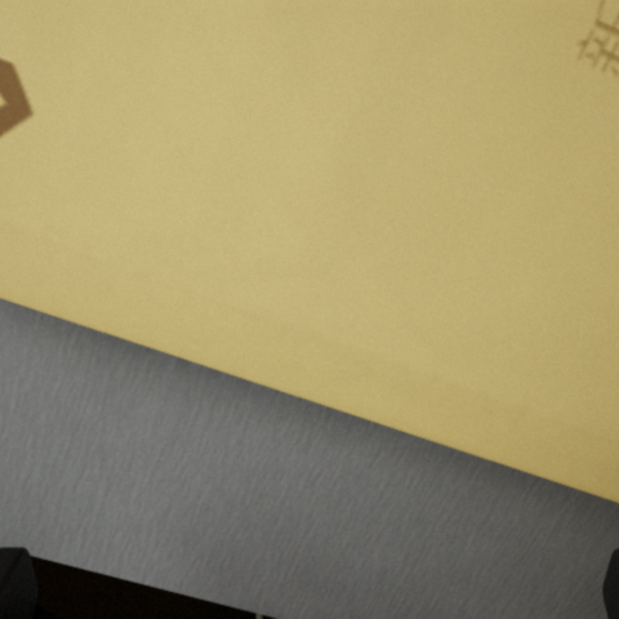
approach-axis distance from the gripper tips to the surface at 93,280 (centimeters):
1.3
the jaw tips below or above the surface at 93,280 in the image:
below
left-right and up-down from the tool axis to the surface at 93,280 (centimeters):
3.2 to the left, then 4.3 up
